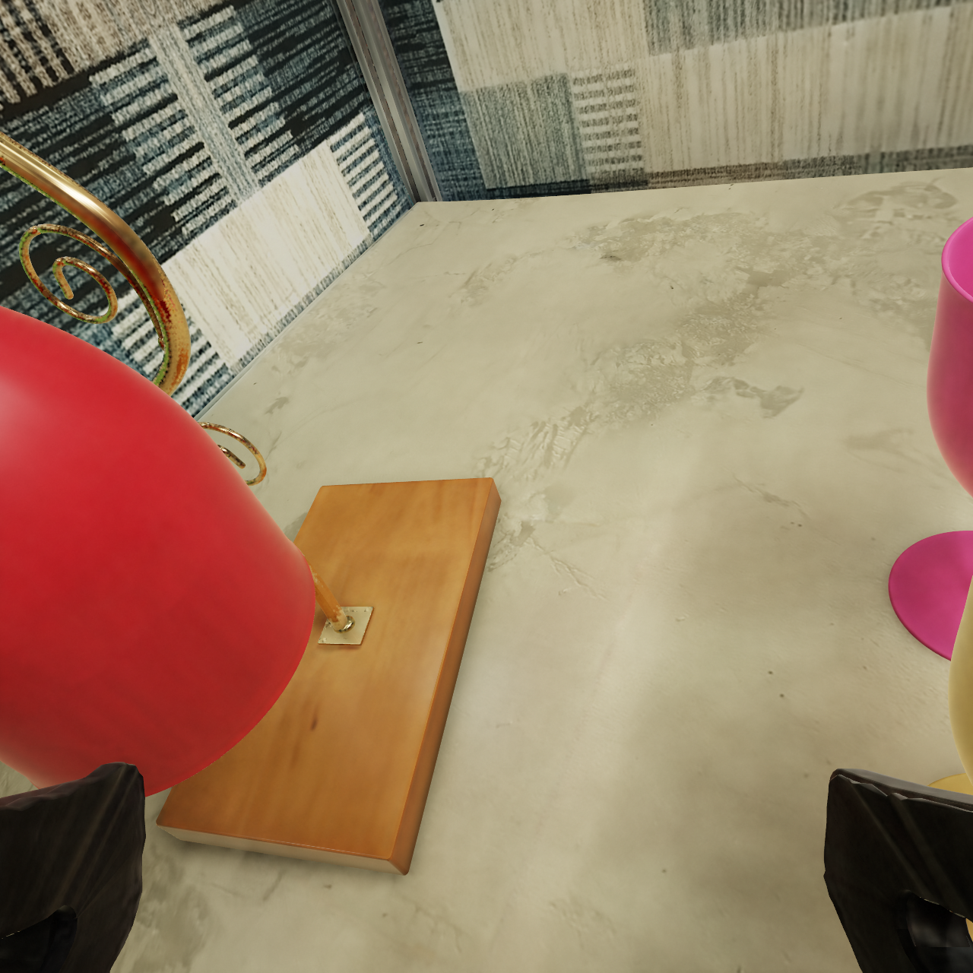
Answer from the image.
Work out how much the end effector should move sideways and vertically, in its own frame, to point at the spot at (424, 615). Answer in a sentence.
To line the gripper up with the spot at (424, 615) in its own frame, it should move 1.3 inches to the left and 2.2 inches down.
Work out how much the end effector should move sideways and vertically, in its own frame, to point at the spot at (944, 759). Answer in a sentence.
It's 6.9 inches to the right and 3.3 inches down in the gripper's frame.
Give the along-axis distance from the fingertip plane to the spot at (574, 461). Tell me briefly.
14.1 inches from the fingertips.
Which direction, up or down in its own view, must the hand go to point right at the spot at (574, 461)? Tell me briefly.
Up, toward the spot at (574, 461).
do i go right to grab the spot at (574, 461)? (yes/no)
yes
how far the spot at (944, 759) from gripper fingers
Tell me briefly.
Something like 10.4 inches.
